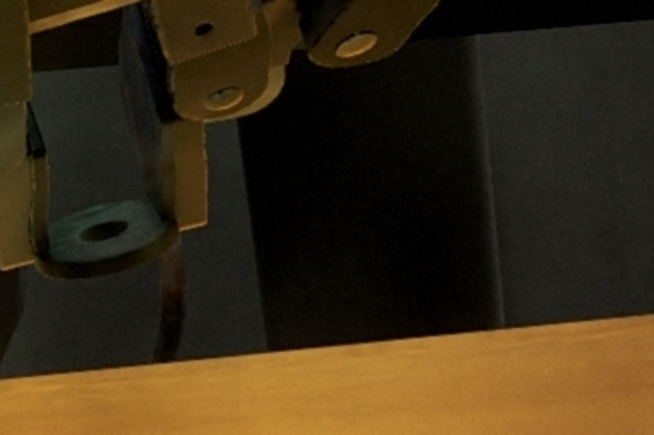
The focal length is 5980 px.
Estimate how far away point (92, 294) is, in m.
2.198
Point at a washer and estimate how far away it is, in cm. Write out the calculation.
Location: (136, 247)
Edges: (34, 258), (177, 222)
Size in pixels = sqrt((177 - 34)**2 + (258 - 222)**2) = 147 px
True size ~ 2.0 cm
Distance = focal length * true size / size in pixels = 5980 * 2.0 / 147 = 81.4 cm
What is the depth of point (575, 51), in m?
2.248
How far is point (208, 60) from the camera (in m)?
0.774
